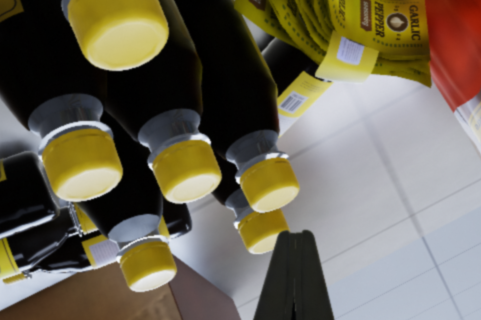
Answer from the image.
Please estimate how far the spot at (311, 16) lies ahead of the gripper tips along its pointing axis. Tell me briefly.
Estimated 32.2 cm.

distance from fingertips to the spot at (12, 43)? Tell me briefly.
Estimated at 23.5 cm.

Would you need to slide right to line up with the spot at (2, 56)? Write 1 for yes and 0 for no.
0

